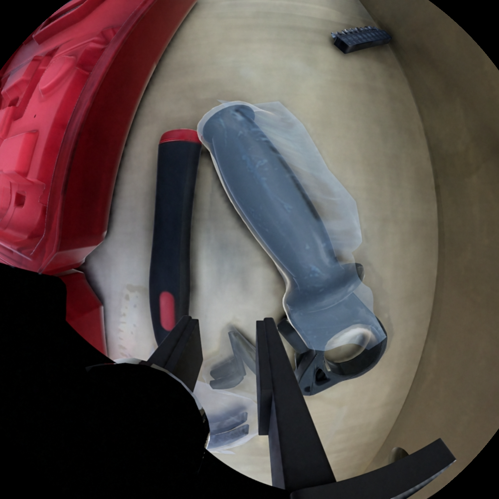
**Still short of the black screwdriver bit strip after the jaws advance 8 centimetres straight ahead? Reply YES or NO.**
NO

**How far do I need to slide sideways to line up with the side handle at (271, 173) (centimetres)? No need to be exact.**
The lateral move that lines the hand up with the side handle is 2 centimetres right.

**How far apart are the fingertips and pixel (181, 280) (centimetres)? No need to be exact.**
Straight-line range from the fingertips to pixel (181, 280): 4 centimetres.

**What's the along-axis gap between the gripper tips and the side handle (centimetres)? No need to be exact.**
Along the tool axis, the side handle sits beyond the tool tip by 1 centimetre.

**To have my jaws aim straight at the black screwdriver bit strip, which way in my camera view: up or down?**
In this camera frame, the fingers aim at the black screwdriver bit strip once they move up.

**How far does the hand have to reach forward to get level with pixel (122, 179) (centimetres)? No need to be exact.**
The forward distance from the fingertips along the tool axis to pixel (122, 179) is 4 centimetres.

